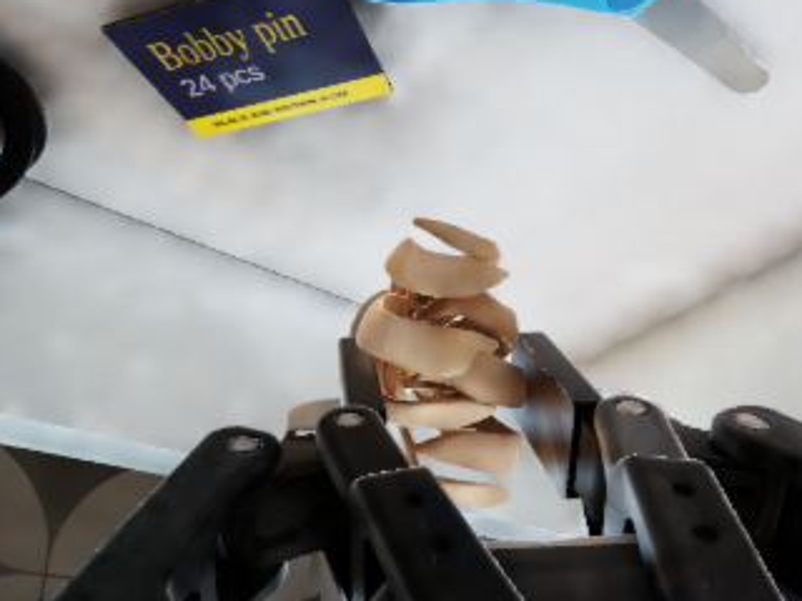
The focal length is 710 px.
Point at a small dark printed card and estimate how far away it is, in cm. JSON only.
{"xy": [186, 48], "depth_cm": 15.3}
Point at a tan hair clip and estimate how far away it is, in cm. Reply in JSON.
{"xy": [394, 329], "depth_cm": 14.9}
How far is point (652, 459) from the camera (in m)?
0.103
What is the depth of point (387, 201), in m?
0.205
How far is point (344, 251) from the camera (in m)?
0.223
